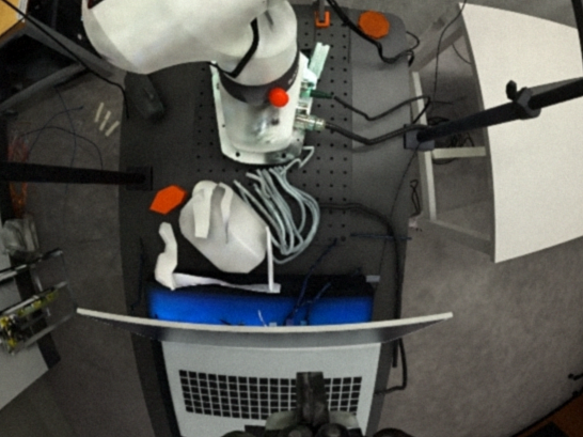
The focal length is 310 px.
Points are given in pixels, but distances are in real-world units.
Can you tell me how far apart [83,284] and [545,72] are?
2.357 m

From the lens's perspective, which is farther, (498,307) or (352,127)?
(498,307)

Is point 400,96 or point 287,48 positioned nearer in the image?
point 287,48

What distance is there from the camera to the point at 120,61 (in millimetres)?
172

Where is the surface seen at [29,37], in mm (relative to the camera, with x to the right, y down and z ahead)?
(-1254, -813, 892)

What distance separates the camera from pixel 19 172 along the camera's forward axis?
0.244 meters

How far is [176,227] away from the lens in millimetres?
598

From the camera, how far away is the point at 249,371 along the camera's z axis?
19.98 inches

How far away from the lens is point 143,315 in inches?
24.60

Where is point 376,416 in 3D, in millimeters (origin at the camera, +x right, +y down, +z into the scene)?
(214, 513, 662)

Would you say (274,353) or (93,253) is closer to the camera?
(274,353)

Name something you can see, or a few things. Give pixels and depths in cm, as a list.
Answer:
- dark grey rounded block (147, 95): 49.9 cm
- coiled grey cable (276, 218): 56.9 cm
- white vr headset (211, 214): 47.7 cm

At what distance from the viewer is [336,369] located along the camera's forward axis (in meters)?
0.507

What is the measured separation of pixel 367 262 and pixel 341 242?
0.077 meters

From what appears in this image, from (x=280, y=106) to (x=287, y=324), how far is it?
35.4 centimetres

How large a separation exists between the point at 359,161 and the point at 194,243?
34.2 cm

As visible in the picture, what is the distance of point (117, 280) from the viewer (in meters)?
1.497

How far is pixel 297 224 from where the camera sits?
1.904 ft
